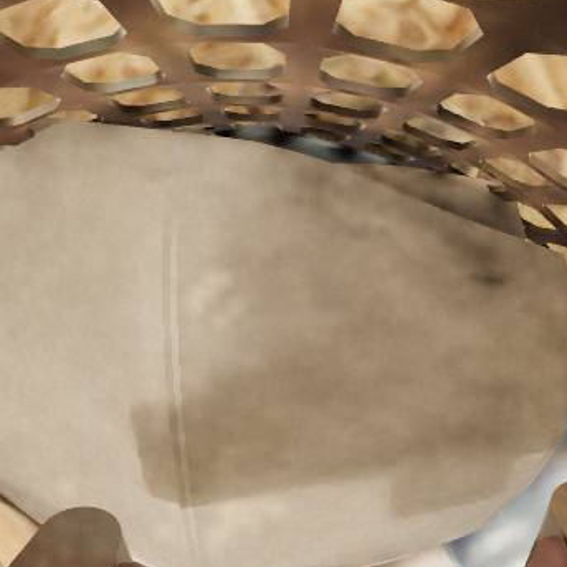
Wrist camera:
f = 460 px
Could you work out the distance between the gray cloth at (60, 278) and pixel (331, 209)? -> 8.0 cm
between pixel (547, 480) and the gray cloth at (60, 278) which is further from camera -> pixel (547, 480)
How distant is pixel (76, 91) from pixel (129, 526)? -> 15.3 cm
please estimate depth for pixel (129, 526) -> 15.5 cm
